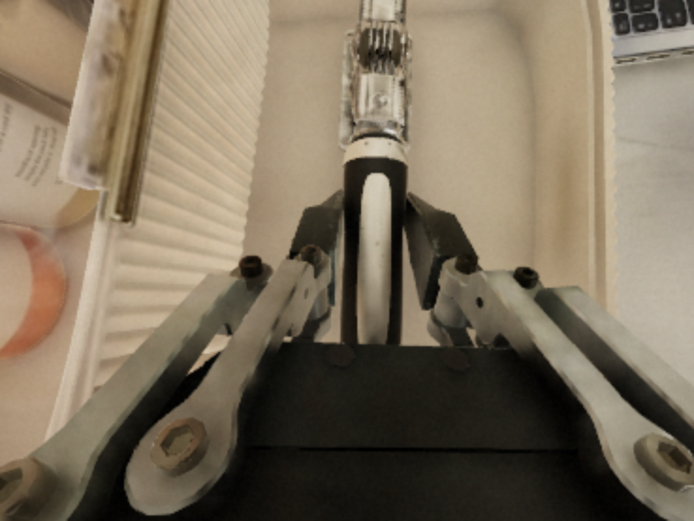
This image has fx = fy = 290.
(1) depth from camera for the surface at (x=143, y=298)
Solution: 7.7 cm
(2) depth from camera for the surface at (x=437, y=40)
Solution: 16.3 cm
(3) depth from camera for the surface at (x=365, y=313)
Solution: 10.6 cm
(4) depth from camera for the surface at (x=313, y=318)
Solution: 7.8 cm
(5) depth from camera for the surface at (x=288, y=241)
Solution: 16.7 cm
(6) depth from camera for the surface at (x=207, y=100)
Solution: 9.4 cm
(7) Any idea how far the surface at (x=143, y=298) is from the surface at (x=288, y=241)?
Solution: 9.4 cm
